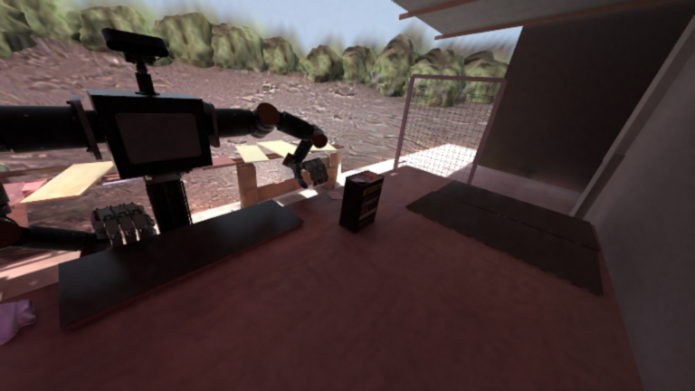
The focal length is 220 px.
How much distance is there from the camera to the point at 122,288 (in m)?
0.60

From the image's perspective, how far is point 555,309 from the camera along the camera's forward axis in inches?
28.26

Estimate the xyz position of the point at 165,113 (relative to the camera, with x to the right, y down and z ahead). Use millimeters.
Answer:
(-670, -301, 819)

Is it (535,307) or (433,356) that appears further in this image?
(535,307)

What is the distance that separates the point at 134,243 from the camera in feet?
2.47

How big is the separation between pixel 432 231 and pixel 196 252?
0.96m

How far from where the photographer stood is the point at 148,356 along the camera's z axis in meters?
0.48

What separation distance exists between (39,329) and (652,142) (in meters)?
2.38

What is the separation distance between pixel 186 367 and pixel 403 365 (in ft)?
1.56

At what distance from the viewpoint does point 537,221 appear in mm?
1256

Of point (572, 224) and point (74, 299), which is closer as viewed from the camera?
point (74, 299)

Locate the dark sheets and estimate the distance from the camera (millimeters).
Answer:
(586, 276), 872 millimeters

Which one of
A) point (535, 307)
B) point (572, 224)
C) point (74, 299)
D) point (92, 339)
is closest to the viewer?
point (92, 339)

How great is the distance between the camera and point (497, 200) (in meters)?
1.47

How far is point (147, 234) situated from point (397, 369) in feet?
2.84

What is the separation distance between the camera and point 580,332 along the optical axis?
0.65m

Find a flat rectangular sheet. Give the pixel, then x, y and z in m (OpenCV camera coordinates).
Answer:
(130,276), at (-0.617, 0.231, 0.634)

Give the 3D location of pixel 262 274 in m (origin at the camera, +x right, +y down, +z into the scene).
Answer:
(-0.272, 0.255, 0.717)

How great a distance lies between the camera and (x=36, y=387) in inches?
16.50
